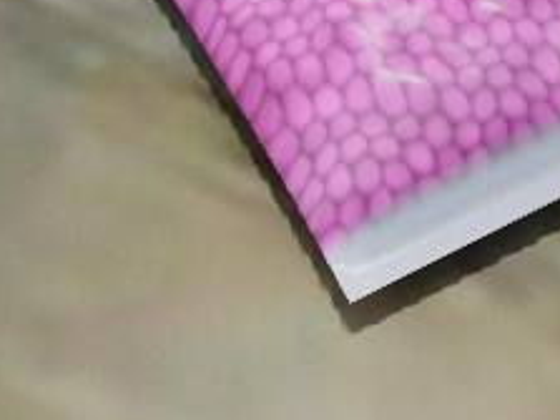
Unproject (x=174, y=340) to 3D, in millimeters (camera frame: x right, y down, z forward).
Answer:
(-10, 12, 164)

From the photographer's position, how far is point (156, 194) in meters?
0.172

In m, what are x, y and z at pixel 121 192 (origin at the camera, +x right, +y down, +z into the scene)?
(-0.015, -0.002, 0.172)

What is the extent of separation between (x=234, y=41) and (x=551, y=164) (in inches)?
1.25

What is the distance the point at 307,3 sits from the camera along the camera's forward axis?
0.546 ft

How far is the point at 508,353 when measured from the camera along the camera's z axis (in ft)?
0.535

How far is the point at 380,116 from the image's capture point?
0.162m

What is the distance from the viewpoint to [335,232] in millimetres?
162

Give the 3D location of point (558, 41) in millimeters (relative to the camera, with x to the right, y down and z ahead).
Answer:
(26, -16, 166)

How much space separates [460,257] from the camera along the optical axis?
0.168m

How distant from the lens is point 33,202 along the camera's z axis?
17.2 cm

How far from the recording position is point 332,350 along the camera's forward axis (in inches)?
6.44

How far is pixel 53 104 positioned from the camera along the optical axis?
0.177 m
